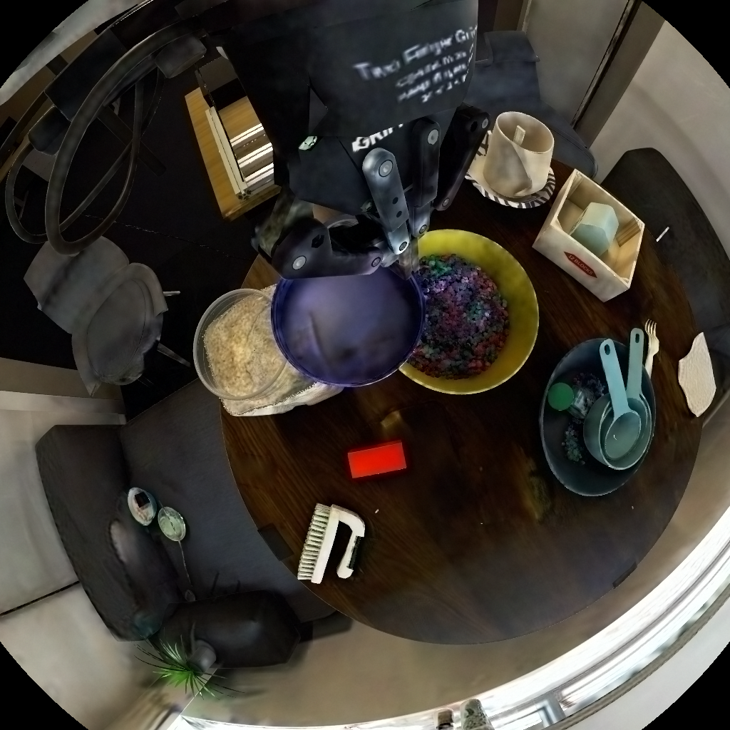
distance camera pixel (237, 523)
106 cm
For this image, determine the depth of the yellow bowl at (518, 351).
30 cm
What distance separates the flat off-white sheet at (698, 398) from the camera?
30 cm
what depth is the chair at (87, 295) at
106 cm
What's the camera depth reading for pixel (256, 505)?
36 cm
